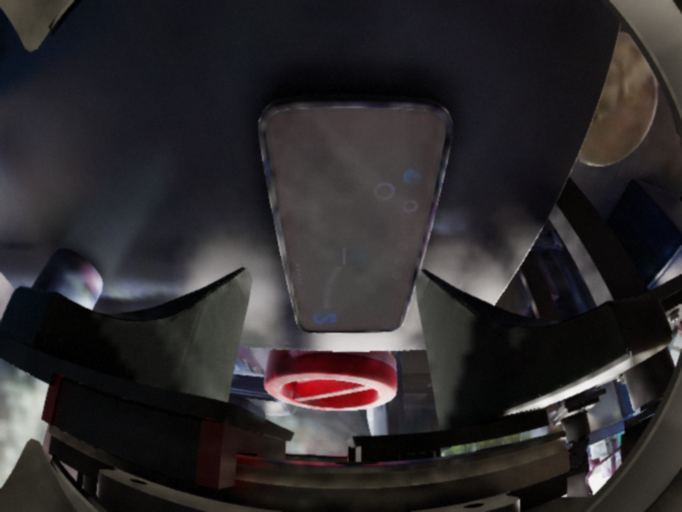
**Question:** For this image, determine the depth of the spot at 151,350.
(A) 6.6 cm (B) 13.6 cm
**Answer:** A

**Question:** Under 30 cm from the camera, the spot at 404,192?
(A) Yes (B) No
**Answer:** A

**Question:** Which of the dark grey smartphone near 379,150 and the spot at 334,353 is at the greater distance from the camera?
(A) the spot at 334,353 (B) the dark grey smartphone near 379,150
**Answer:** A

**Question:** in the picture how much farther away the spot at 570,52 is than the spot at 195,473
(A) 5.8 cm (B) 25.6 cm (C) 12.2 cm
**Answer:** A

